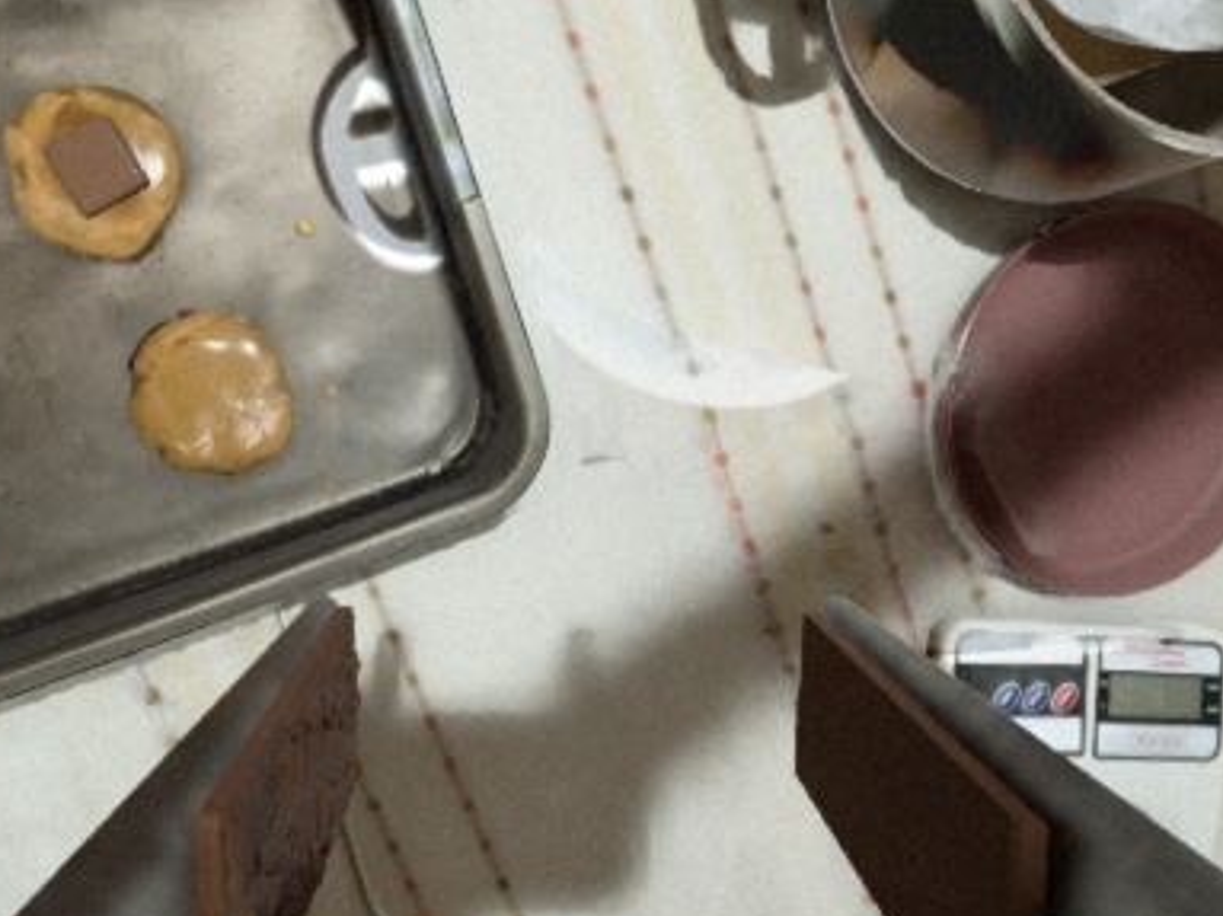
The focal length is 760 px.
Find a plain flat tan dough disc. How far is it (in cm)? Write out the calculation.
Pixel: (237, 397)
Opposite edges: (130, 397), (289, 397)
Span in pixels = 289 - 130 = 159 px
Physical span ~ 5.9 cm
Distance = focal length * physical span / span in pixels = 760 * 5.9 / 159 = 28.2 cm
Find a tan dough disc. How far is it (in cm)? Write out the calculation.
Pixel: (122, 183)
Opposite edges: (92, 86), (92, 255)
Span in pixels = 255 - 86 = 169 px
Physical span ~ 6.0 cm
Distance = focal length * physical span / span in pixels = 760 * 6.0 / 169 = 27.0 cm
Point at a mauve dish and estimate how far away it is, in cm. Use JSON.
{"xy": [1058, 442], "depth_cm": 36.1}
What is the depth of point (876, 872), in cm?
8.3
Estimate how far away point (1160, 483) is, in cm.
37.3
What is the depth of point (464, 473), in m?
0.314
